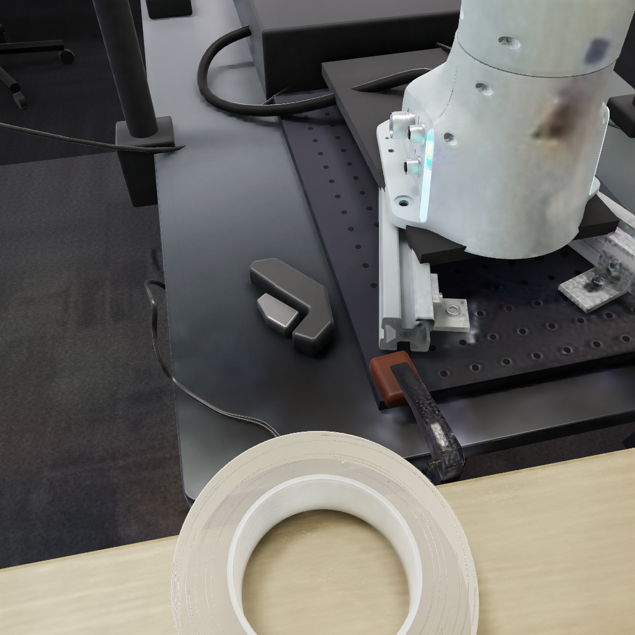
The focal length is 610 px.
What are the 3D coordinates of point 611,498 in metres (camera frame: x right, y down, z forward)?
(0.145, 0.089, 0.300)

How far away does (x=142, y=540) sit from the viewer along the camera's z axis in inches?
44.78

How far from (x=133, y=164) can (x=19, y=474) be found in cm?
83.8

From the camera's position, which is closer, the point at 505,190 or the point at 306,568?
the point at 306,568

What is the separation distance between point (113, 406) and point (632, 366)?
1.12m

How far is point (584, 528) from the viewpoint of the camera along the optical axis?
291mm

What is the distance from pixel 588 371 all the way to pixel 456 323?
0.356ft

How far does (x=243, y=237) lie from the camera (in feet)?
1.92

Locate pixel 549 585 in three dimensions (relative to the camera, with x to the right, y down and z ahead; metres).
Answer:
(0.104, 0.120, 0.273)

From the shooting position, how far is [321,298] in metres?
0.50

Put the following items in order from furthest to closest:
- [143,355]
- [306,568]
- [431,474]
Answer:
[143,355] → [431,474] → [306,568]

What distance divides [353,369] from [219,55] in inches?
21.91

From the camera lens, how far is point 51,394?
1369 millimetres

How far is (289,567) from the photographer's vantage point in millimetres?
281

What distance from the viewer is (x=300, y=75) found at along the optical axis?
72.8 centimetres

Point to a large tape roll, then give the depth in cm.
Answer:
[316,479], 27.8 cm

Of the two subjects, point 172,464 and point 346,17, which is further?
point 172,464

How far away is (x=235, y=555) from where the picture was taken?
0.26 meters

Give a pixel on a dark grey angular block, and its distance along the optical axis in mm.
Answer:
[307, 293], 508 mm
